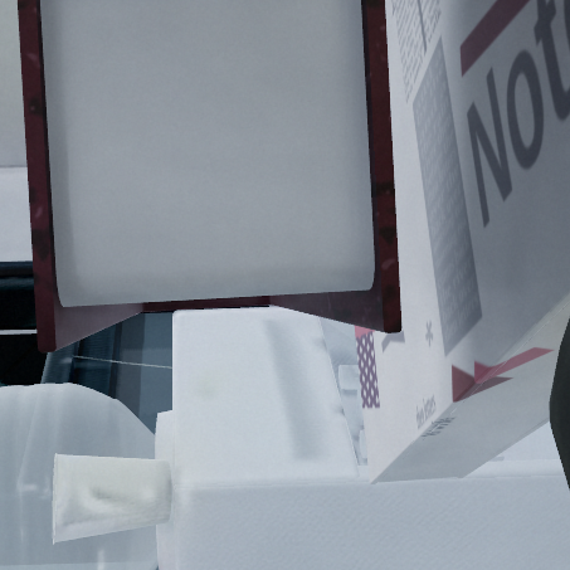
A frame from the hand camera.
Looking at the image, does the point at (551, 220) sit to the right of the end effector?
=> yes
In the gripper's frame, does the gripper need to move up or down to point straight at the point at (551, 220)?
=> down
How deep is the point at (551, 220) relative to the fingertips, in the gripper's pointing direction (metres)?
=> 0.095 m
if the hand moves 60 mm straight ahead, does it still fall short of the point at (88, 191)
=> no
